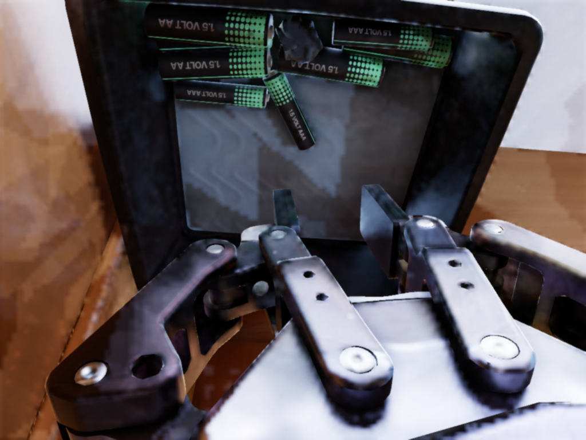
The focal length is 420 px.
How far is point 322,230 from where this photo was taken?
27.4 centimetres

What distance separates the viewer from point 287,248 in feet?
0.37

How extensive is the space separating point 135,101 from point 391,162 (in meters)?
0.14

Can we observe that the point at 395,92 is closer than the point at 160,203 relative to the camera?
Yes

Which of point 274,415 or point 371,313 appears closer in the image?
point 274,415

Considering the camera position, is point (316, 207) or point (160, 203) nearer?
point (160, 203)

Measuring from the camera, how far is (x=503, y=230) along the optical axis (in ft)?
0.40

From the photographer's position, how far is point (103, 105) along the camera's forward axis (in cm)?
17.0

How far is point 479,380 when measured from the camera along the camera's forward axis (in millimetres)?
71

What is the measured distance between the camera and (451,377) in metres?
0.07

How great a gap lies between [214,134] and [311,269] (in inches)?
6.06

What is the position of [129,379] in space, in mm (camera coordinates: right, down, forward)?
(-29, 28, 73)

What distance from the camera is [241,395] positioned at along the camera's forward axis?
0.237ft

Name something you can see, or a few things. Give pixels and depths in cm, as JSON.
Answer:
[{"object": "battery", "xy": [284, 91], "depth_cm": 20.4}]

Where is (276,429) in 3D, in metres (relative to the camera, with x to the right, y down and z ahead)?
(-0.003, 0.033, 0.066)

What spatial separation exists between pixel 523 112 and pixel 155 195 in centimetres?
20.6

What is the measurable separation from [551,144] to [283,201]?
0.18 metres

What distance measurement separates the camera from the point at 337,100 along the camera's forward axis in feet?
0.71
